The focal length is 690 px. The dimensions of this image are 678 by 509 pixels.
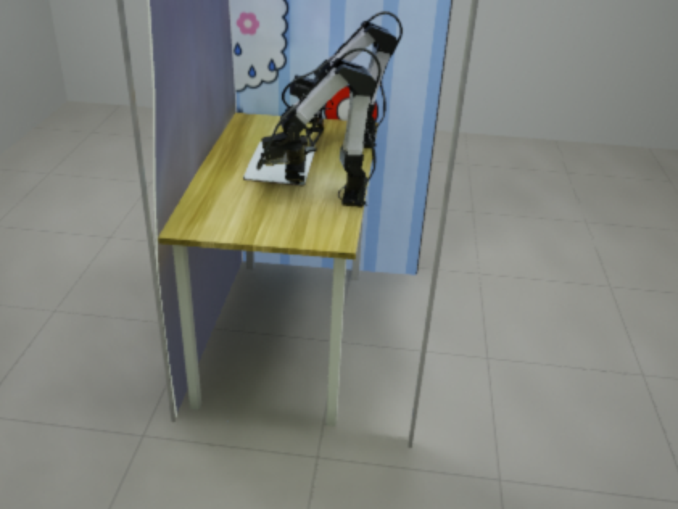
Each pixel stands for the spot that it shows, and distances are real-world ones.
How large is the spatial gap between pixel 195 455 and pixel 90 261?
1.309 m

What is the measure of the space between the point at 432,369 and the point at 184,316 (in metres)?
1.009

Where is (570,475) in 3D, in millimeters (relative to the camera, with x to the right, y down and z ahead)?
(763, 729, 2273)

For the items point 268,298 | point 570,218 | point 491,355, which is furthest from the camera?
point 570,218

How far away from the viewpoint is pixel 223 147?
255.4 cm

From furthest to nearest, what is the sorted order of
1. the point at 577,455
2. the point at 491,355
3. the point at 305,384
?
the point at 491,355 > the point at 305,384 > the point at 577,455

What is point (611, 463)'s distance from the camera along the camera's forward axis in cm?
232.6

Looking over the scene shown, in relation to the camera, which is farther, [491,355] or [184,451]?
[491,355]

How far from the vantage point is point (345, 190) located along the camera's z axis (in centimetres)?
227.1

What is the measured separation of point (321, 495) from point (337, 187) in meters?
0.998

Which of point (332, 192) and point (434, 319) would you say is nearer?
point (332, 192)

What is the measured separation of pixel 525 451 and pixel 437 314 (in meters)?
0.774

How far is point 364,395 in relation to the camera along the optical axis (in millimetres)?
2541

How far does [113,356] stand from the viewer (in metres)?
2.655

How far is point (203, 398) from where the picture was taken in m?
2.490

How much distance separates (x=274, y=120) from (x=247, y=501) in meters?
1.474

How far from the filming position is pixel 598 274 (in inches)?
129.41

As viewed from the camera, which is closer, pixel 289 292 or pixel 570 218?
pixel 289 292

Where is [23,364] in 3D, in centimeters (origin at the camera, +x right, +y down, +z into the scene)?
(-120.1, 41.9, 259.5)

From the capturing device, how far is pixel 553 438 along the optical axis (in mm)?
2405

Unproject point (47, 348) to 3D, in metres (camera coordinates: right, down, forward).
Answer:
(-1.143, 0.369, 2.677)

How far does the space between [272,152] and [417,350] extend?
1087 millimetres

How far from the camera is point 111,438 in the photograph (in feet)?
7.587
